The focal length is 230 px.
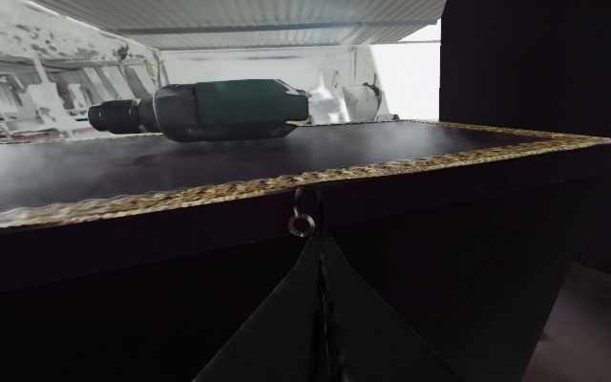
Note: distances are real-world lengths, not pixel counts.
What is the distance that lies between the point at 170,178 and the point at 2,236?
70mm

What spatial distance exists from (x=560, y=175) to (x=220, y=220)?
0.24m

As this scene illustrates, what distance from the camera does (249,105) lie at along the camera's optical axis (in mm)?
249

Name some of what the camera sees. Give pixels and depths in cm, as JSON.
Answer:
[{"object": "power drill", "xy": [218, 109], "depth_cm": 24.8}, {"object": "thin metal hook", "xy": [305, 186], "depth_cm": 10.1}]

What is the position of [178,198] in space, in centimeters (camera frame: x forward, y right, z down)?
(10.8, -5.9, 0.3)

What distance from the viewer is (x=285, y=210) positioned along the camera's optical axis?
116mm

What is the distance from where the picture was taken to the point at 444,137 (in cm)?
23.5

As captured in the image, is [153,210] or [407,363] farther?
[153,210]

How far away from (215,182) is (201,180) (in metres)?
0.01

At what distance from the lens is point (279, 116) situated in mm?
257

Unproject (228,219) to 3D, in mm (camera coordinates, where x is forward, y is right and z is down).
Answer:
(109, -36, 13)

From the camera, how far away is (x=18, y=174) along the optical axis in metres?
0.17

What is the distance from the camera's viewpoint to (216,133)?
25.9 centimetres

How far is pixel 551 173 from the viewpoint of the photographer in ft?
0.55

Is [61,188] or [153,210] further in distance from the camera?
[61,188]

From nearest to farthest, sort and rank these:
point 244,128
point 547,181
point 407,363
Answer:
point 407,363
point 547,181
point 244,128

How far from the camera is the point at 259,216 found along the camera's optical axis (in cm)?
11.3

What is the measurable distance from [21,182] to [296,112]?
225mm
